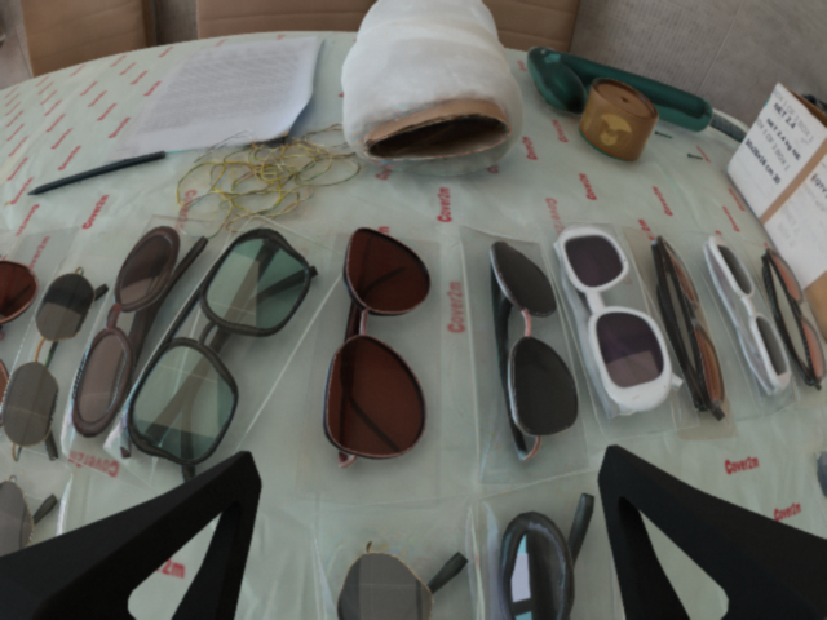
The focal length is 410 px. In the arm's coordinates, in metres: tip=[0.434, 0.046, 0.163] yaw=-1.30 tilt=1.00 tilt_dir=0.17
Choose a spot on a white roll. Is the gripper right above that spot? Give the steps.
White roll: pixel (408, 60)
Going straight down, the gripper lands at: (403, 505)
Gap right in the image ≈ -0.007 m
Gap up in the image ≈ 0.292 m
Image right, in the arm's axes = (cos(yaw), sin(yaw)) = (cos(-1.30), sin(-1.30)) = (0.267, -0.964)
Image up, in the arm's axes = (-sin(yaw), cos(yaw)) = (0.964, 0.267)
Move = gap right · image right + gap up · image up = -0.007 · (0.267, -0.964) + 0.292 · (0.964, 0.267) = (0.280, 0.085) m
Target = tip + move = (0.434, 0.046) + (0.280, 0.085) = (0.714, 0.131) m
Distance to move = √(0.280² + 0.085²) = 0.293 m
Lined up (within 0.02 m)? 0.293 ≥ 0.02, so no
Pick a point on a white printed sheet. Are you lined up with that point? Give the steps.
White printed sheet: pixel (250, 91)
Going straight down, the gripper lands at: (403, 505)
Gap right in the image ≈ -0.179 m
Gap up in the image ≈ 0.394 m
Image right, in the arm's axes = (cos(yaw), sin(yaw)) = (cos(-1.30), sin(-1.30)) = (0.267, -0.964)
Image up, in the arm's axes = (-sin(yaw), cos(yaw)) = (0.964, 0.267)
Move = gap right · image right + gap up · image up = -0.179 · (0.267, -0.964) + 0.394 · (0.964, 0.267) = (0.332, 0.278) m
Target = tip + move = (0.434, 0.046) + (0.332, 0.278) = (0.766, 0.324) m
Distance to move = √(0.332² + 0.278²) = 0.433 m
Lined up (within 0.02 m)? 0.433 ≥ 0.02, so no
